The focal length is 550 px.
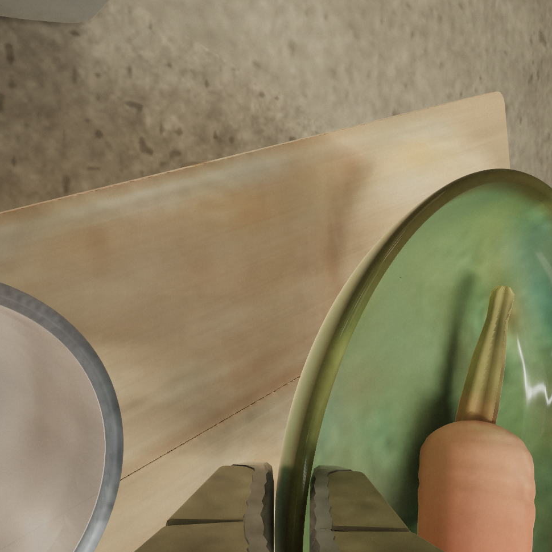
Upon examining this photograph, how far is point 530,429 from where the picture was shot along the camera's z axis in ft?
0.868

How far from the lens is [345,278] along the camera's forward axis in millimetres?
385

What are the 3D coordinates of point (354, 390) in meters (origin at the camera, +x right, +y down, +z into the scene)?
(0.027, 0.040, 0.192)

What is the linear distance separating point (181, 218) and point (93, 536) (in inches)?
7.06

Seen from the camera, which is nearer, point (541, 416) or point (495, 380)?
point (495, 380)

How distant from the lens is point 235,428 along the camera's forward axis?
13.17 inches

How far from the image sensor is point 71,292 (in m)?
0.264

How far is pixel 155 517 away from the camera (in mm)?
304

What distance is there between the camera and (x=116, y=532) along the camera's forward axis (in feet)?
0.951

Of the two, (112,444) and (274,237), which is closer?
(112,444)

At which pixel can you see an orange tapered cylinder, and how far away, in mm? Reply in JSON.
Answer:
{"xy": [456, 497], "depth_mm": 189}

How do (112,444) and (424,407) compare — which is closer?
(112,444)

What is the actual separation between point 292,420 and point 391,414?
0.246 ft

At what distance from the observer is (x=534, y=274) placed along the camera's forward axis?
9.59 inches

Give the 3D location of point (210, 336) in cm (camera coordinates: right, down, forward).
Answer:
(-3.8, 3.5, 31.7)

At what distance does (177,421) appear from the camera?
12.12 inches

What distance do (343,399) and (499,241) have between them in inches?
3.80

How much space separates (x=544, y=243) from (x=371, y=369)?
3.85 inches
